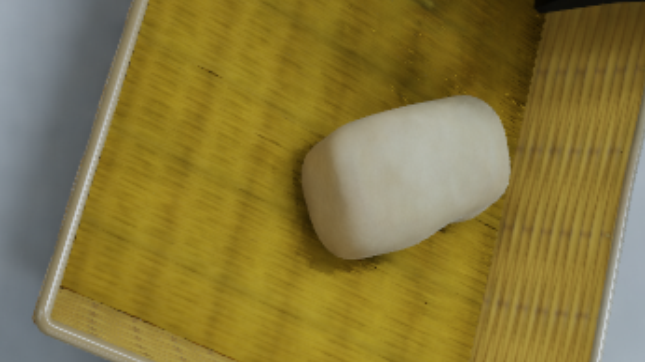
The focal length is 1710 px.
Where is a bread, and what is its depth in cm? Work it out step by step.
Position in the image: (405, 196)
Edge pixels: (389, 110), (425, 238)
Size in pixels = sqrt((425 - 389)^2 + (238 - 110)^2) = 133 px
Actual size ≈ 6.2 cm
Distance = focal length * actual size / size in pixels = 1710 * 6.2 / 133 = 79.7 cm
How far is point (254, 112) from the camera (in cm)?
78.1
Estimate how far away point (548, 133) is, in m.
0.877
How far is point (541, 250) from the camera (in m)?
0.851
